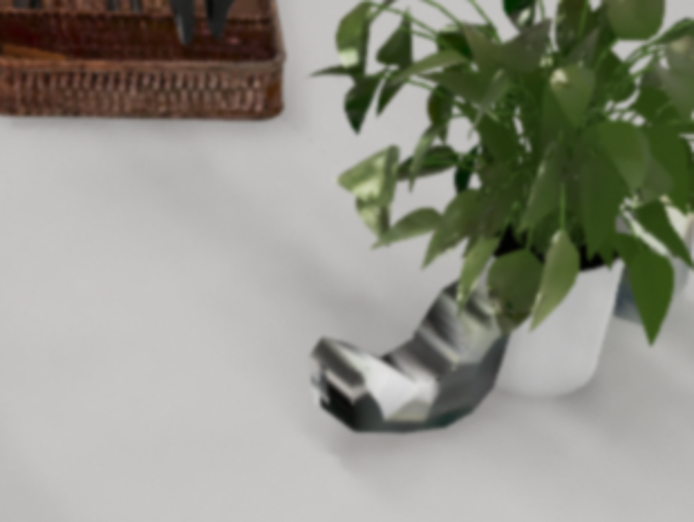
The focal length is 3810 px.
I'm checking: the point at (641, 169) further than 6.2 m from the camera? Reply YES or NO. NO
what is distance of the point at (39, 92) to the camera 2.97 m
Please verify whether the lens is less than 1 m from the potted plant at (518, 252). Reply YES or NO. NO
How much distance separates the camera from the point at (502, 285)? 2.59 m
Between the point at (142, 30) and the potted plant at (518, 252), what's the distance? 0.57 m
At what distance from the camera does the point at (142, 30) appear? 3.05 m
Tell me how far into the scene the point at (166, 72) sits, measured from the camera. 3.05 m
